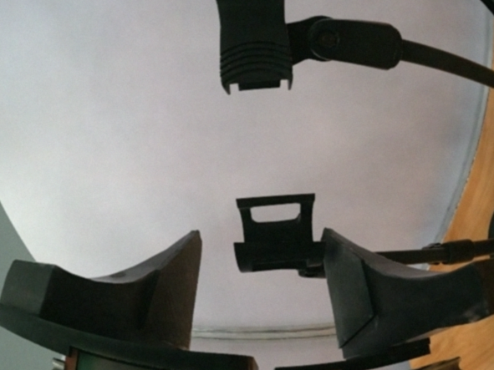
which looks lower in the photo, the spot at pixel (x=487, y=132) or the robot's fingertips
The robot's fingertips.
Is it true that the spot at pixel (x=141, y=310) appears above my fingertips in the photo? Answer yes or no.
No.
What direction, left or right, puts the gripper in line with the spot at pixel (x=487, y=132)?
right
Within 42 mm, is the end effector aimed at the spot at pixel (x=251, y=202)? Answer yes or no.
Yes.
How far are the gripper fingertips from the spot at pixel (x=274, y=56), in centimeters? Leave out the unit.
9.6
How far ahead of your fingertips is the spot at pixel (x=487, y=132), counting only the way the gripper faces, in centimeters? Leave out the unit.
13.5
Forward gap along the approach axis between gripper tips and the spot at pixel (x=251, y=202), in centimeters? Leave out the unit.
0.6
